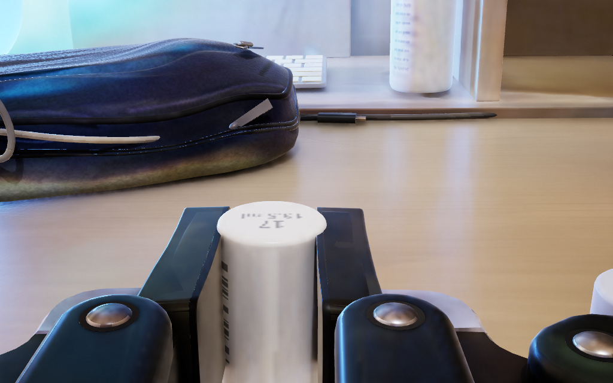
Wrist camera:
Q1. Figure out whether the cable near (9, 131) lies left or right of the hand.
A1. left

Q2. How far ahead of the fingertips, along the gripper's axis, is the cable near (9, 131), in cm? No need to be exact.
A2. 21

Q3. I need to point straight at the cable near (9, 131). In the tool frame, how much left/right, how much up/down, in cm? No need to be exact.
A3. left 13, then down 2

